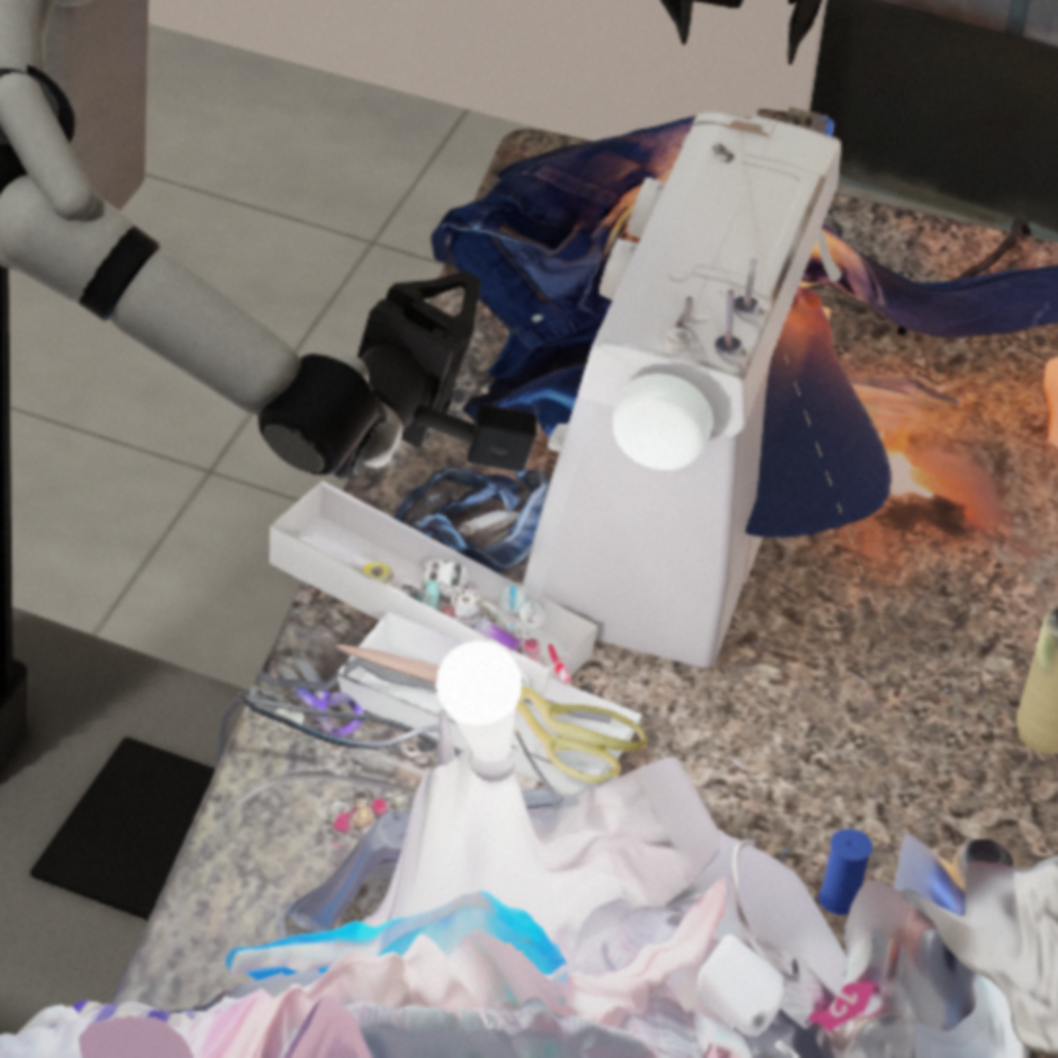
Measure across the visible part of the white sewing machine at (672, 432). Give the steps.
Actual size ≈ 43.2 cm
Edge pixels: (609, 644), (769, 109)
Size in the image = sqrt((769 - 609)^2 + (644 - 109)^2) = 558 px
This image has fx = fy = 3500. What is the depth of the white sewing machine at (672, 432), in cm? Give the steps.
Distance = focal length * actual size / size in the image = 3500 * 43.2 / 558 = 271.0 cm
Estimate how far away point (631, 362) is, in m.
2.499
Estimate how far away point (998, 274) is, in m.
3.014
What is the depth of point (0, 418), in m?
3.107
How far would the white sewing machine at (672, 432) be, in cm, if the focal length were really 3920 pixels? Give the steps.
Distance = focal length * actual size / size in the image = 3920 * 43.2 / 558 = 303.5 cm
